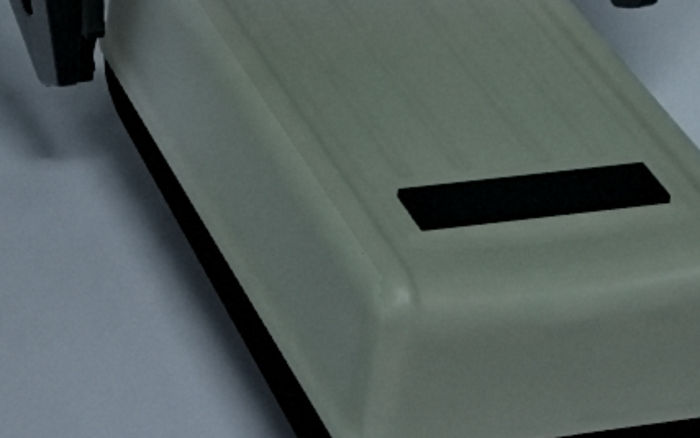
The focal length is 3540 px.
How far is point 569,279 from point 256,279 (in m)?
0.046

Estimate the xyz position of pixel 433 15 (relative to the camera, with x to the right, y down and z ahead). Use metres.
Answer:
(0.011, -0.026, 0.447)

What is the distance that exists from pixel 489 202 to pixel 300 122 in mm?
28

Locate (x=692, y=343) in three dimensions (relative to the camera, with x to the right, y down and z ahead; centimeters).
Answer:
(3.9, 1.4, 40.1)

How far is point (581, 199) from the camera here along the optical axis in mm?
404

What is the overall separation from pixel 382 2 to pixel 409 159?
4.2 centimetres

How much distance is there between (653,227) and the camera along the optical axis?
404 mm

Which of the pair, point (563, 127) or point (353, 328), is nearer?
point (353, 328)

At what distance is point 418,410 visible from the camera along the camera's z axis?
39.3 cm

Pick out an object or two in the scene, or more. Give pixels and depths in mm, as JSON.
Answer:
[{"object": "whiteboard eraser", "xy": [272, 56], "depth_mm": 434}]

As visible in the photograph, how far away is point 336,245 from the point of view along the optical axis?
39.8 centimetres

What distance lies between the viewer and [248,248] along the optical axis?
42.7 centimetres

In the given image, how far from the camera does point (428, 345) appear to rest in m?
0.389

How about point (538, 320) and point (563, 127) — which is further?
point (563, 127)

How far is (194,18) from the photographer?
445 millimetres

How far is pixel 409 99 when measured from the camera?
1.399 ft

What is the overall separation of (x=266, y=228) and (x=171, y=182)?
1.46 inches
